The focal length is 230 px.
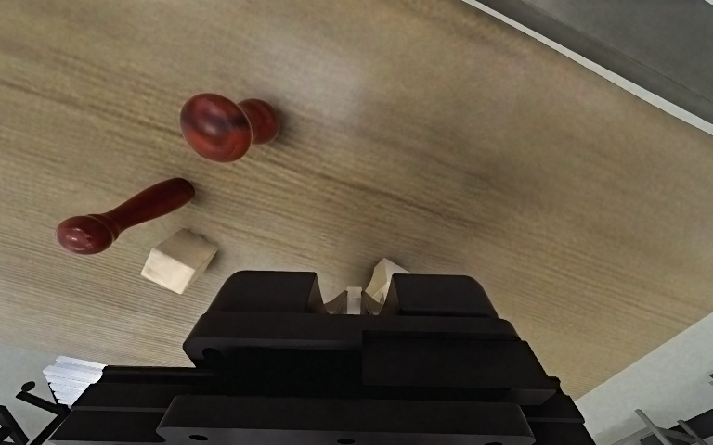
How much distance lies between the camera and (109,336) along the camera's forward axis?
23.9 cm

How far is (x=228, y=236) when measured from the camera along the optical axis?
0.180 metres

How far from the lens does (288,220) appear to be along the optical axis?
172mm

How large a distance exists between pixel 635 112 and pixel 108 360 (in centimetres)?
50.4

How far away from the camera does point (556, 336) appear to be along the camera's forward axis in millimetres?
225

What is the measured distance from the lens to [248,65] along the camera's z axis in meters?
0.127

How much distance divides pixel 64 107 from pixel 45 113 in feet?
0.048

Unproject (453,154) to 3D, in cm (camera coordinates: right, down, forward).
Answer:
(6.2, -4.3, 14.7)

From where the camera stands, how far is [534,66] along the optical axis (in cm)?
12.5

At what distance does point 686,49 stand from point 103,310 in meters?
0.458

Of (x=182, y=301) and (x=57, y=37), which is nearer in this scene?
(x=57, y=37)

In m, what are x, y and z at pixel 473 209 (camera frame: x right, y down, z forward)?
(0.083, -0.010, 0.164)

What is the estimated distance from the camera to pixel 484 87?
0.426ft

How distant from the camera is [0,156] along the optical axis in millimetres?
154

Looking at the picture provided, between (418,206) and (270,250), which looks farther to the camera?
(270,250)

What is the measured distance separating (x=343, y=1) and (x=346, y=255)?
0.153 m
